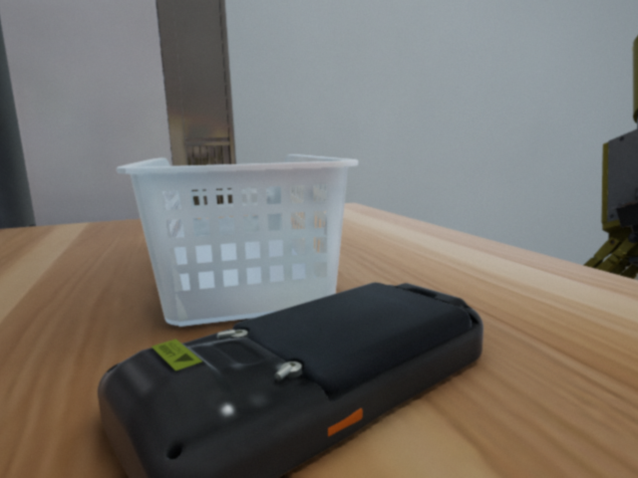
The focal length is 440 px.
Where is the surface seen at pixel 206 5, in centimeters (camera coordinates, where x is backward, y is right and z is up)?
(-70.1, -17.5, 36.7)

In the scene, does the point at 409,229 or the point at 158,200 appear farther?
the point at 409,229

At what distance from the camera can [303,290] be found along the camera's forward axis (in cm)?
25.3

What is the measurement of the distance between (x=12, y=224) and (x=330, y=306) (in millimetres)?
1009

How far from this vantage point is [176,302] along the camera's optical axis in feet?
0.783

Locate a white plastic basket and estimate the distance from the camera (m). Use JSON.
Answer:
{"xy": [202, 284], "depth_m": 0.313}

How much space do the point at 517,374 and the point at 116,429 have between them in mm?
151

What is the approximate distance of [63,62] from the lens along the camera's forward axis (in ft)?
2.141

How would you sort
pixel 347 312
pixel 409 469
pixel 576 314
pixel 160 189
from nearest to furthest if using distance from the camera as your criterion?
pixel 409 469, pixel 347 312, pixel 160 189, pixel 576 314

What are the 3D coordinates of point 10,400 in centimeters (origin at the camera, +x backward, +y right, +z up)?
(-17.9, -12.2, -6.4)

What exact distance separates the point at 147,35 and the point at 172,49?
0.130ft

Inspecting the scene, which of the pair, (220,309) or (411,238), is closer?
(220,309)

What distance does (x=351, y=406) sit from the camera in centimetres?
14.4

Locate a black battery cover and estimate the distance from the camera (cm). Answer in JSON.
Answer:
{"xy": [350, 318], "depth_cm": 18.7}

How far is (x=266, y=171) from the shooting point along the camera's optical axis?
23.0 cm

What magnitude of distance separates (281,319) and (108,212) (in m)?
0.613

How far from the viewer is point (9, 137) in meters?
1.005

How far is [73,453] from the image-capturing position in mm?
146

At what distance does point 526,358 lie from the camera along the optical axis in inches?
7.69
